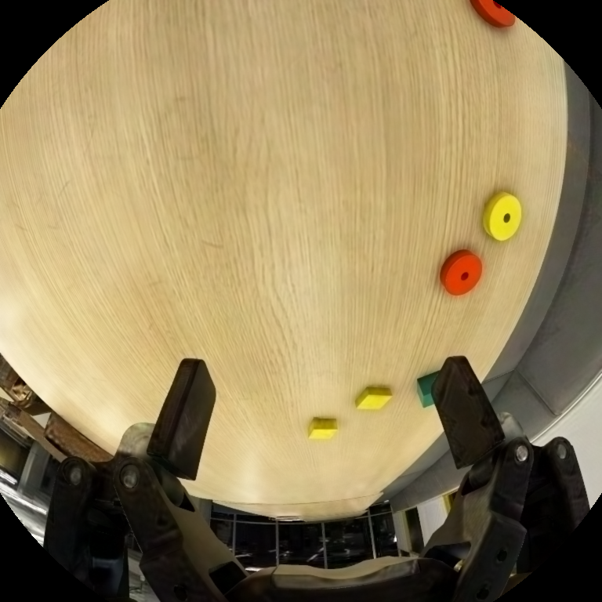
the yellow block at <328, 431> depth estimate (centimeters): 28
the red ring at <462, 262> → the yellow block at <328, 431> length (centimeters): 25
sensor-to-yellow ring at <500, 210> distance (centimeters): 12
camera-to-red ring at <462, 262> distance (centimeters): 15
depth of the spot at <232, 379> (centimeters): 23
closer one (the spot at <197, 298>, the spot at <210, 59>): spot at <210, 59>
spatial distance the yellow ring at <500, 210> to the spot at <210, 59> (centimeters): 20
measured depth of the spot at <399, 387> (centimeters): 26
